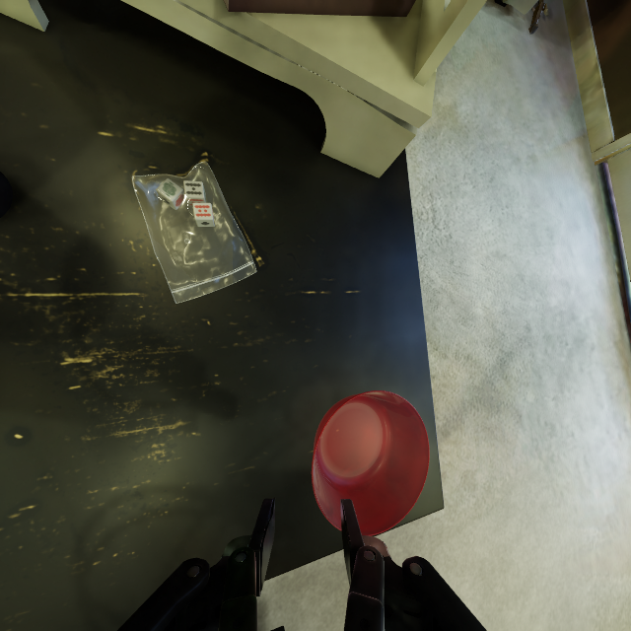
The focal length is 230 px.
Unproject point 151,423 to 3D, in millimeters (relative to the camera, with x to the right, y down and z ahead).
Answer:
(-139, 91, 198)

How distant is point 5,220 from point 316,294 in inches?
10.17

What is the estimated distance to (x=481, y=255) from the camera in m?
0.910

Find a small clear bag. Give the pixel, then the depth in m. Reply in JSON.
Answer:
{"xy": [199, 222], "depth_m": 0.209}

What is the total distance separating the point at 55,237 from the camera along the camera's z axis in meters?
0.190

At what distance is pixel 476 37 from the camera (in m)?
1.044

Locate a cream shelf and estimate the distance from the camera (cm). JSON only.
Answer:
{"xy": [382, 106], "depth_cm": 21.8}

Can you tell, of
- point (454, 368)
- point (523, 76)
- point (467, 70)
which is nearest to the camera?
point (454, 368)

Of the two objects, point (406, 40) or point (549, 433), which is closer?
point (406, 40)

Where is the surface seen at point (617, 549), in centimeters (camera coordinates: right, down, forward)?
(128.1, 99.3, 99.4)

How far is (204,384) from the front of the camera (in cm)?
21.4

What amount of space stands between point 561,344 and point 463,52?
4.338 ft

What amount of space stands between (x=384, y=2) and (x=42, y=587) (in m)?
0.529

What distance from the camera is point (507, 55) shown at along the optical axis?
1.104 meters

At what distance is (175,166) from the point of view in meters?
0.225

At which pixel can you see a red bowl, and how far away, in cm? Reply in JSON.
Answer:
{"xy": [361, 458], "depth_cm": 25.3}

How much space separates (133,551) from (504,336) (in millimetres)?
1135

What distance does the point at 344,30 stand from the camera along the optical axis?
0.197 meters

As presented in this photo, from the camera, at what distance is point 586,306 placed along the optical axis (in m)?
1.099

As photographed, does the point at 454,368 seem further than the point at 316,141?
Yes
